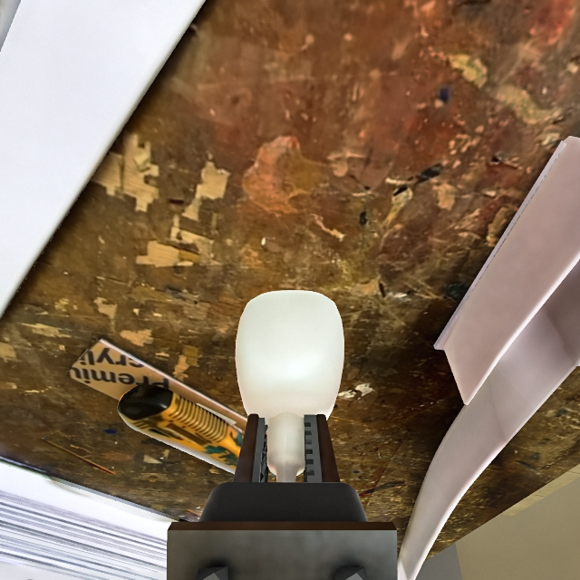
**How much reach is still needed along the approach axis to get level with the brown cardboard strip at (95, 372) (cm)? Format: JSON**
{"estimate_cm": 12.8}

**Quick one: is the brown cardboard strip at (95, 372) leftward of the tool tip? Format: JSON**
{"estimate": true}

